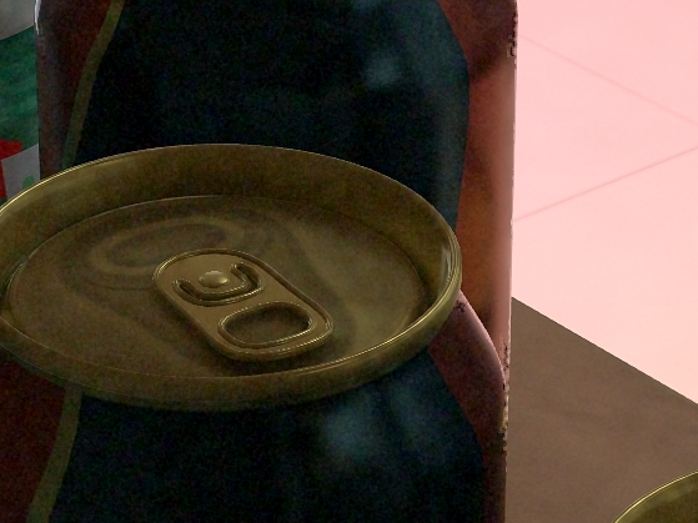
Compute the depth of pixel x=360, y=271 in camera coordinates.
17.0 in.
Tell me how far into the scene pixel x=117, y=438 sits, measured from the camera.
16.1 in.
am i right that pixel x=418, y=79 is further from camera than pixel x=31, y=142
No.
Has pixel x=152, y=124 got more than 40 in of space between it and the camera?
No.
